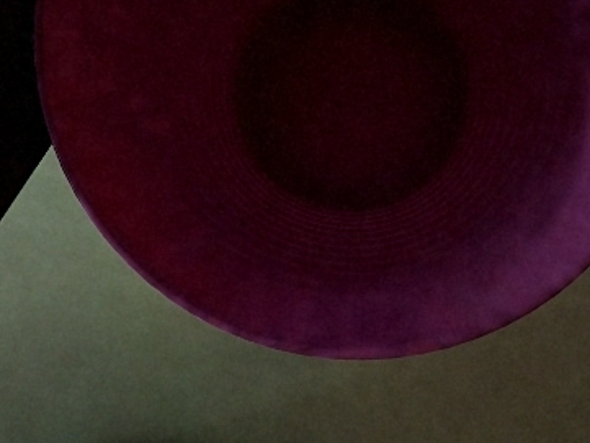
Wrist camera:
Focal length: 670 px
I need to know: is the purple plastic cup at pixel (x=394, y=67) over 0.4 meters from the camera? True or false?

false

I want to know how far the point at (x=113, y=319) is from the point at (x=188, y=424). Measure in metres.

0.040 meters

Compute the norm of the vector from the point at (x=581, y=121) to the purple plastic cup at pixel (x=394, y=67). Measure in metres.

0.070 meters

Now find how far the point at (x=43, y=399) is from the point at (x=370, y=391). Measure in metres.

0.102 meters

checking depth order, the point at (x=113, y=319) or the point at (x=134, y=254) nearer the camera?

the point at (x=134, y=254)

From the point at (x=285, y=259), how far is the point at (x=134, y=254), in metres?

0.032 meters

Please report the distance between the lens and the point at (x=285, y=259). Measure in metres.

0.108 meters

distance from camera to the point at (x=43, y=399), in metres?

0.224 meters

